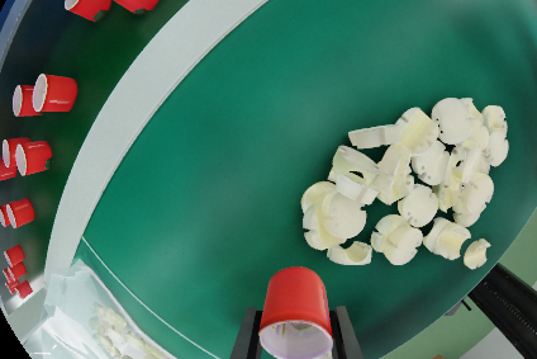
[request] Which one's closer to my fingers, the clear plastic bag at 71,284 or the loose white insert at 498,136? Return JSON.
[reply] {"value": "loose white insert"}
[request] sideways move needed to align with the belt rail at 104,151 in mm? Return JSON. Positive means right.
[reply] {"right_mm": -140}
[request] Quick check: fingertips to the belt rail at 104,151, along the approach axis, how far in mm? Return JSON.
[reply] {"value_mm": 53}
